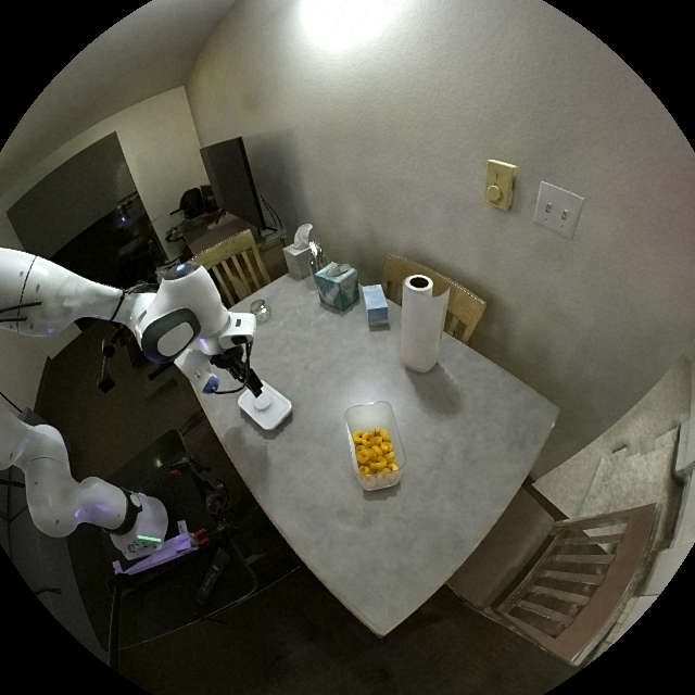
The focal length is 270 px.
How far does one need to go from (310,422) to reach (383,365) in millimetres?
276

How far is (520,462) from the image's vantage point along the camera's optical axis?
0.55 metres

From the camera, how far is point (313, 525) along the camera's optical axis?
1.750 ft

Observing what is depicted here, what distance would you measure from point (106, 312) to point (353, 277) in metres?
0.77

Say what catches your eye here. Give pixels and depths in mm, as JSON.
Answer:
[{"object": "white lid", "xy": [263, 406], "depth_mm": 715}, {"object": "light blue box", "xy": [376, 305], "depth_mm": 876}, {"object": "chair", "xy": [244, 239], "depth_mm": 1374}, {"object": "white paper towel roll", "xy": [429, 323], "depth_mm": 631}, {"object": "clear container", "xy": [358, 418], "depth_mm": 603}]

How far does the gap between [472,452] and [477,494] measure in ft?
0.36

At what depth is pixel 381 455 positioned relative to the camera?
0.60 meters

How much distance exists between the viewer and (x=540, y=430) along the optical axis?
595 mm

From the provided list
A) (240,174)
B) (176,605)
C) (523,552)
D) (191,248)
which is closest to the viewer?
(176,605)

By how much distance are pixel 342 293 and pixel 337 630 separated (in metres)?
1.48

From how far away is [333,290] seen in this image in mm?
949

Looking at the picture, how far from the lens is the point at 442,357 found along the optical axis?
80.5 centimetres

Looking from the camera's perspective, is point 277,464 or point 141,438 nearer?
point 277,464

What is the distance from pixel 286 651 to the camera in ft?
2.25

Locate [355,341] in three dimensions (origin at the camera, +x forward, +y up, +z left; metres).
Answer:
(0.893, 0.019, -0.026)

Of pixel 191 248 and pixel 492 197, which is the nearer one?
pixel 492 197

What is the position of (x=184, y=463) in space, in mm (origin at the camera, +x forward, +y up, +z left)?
(623, -321, 454)

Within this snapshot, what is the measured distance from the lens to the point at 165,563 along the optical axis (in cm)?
44.9
